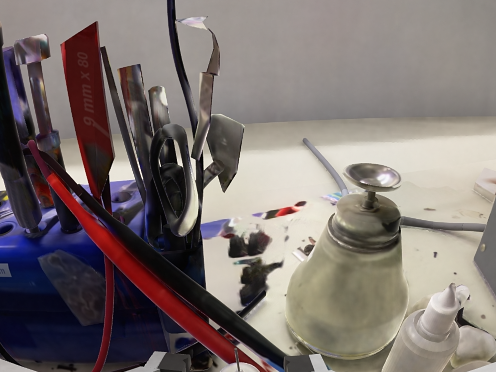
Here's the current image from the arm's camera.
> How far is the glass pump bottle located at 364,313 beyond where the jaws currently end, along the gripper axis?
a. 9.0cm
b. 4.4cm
b
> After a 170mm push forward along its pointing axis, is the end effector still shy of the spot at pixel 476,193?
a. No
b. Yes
b
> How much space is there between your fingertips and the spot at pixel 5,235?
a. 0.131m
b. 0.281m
a
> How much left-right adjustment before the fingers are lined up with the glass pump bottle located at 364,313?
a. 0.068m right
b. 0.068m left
a
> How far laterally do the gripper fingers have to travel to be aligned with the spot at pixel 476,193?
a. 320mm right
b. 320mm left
a
